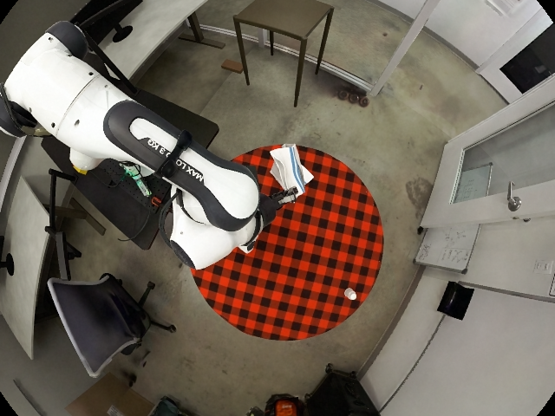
Distance (the white cloth at pixel [282, 172], the spot at pixel [514, 108])	177cm.
Distance (the spot at pixel [329, 216], the spot at pixel [217, 335])	139cm.
Distance (the spot at pixel [492, 300], the spot at pixel [176, 339])	229cm.
Distance (the spot at pixel [499, 197], the spot at pixel [131, 336])	238cm.
the spot at pixel [329, 216] camera distance	100cm.
